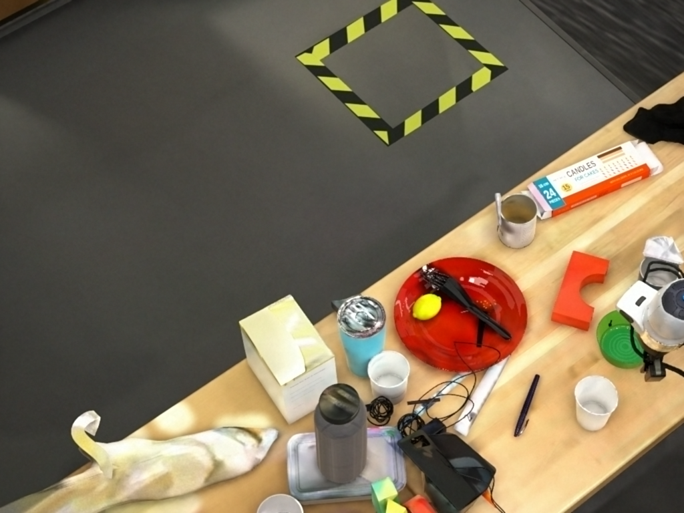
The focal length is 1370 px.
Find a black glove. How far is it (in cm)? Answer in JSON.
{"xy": [662, 125], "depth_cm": 291.5}
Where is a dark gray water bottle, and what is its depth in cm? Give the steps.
Location: (342, 401)
Edges: (315, 433), (367, 433)
Size in pixels = 367 - 315 = 52 px
True size ~ 9.0 cm
Distance from the camera = focal length * true size / size in pixels = 1370 * 9.0 / 52 = 237.1 cm
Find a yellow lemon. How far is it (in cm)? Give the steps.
Location: (424, 304)
Edges: (413, 306), (440, 306)
Size in pixels = 440 - 413 = 27 px
True size ~ 5.3 cm
Distance from the camera = focal length * true size / size in pixels = 1370 * 5.3 / 27 = 268.9 cm
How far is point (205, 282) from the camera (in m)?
3.97
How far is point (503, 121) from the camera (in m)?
4.26
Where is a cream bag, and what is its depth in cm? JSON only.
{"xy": [117, 462], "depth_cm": 250.6}
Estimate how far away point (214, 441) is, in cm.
253.2
